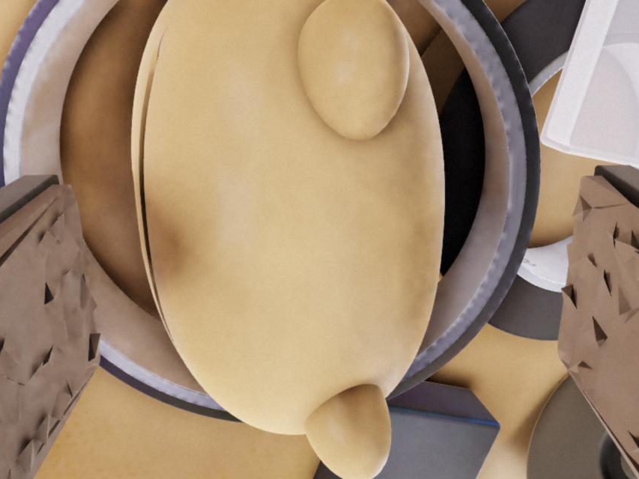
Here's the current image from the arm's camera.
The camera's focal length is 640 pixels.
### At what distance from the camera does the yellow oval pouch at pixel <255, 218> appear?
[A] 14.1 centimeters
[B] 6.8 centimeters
B

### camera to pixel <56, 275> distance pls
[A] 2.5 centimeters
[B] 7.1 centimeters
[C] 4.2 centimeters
B

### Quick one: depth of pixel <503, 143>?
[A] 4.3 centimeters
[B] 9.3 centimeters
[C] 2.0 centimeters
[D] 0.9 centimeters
B

